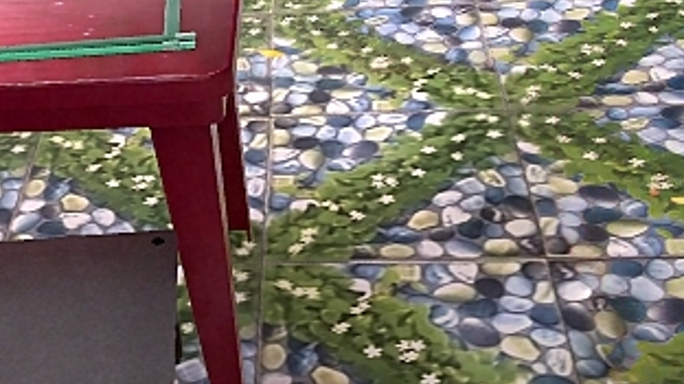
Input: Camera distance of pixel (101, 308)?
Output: 106.0 centimetres
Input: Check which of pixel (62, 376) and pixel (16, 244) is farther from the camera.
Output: Pixel (16, 244)
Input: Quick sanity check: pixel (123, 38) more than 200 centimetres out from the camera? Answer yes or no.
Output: No
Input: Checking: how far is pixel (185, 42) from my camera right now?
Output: 111.4 centimetres
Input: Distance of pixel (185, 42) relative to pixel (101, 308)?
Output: 26.8 centimetres
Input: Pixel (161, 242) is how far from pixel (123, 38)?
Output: 20.5 centimetres
